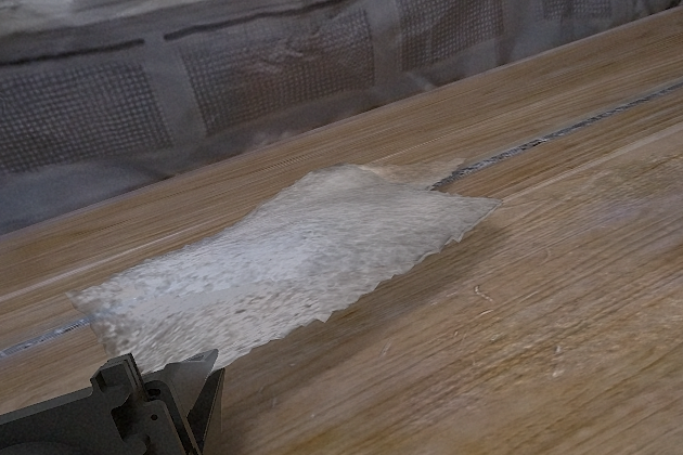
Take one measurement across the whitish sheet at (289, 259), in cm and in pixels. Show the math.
Actual span ≈ 26.0 cm
Edges: (105, 352), (436, 186)
Span in the image = √((436 - 105)² + (352 - 186)²) = 370 px
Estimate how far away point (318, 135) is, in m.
0.738
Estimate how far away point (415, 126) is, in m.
0.695
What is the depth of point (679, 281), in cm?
35.7
